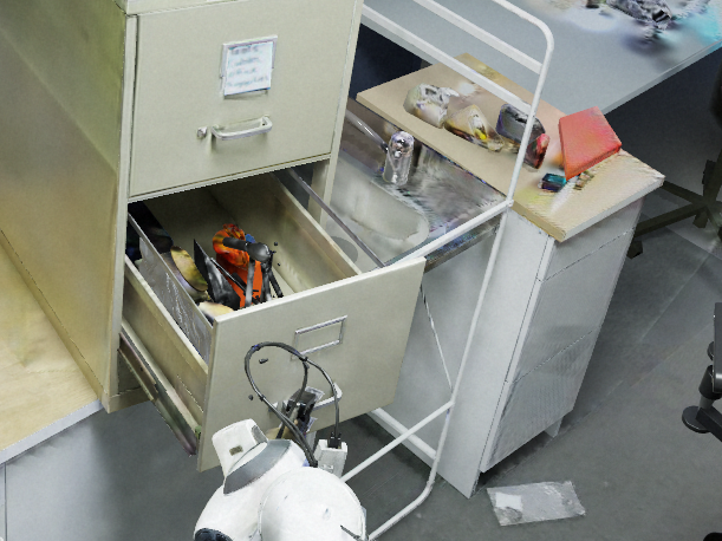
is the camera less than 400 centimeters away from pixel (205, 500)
Yes
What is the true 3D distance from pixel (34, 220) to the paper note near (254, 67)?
Around 59 centimeters
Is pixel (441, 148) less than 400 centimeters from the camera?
Yes
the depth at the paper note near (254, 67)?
Around 192 centimeters
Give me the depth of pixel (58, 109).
Around 206 centimeters
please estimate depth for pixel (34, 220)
Around 230 centimeters
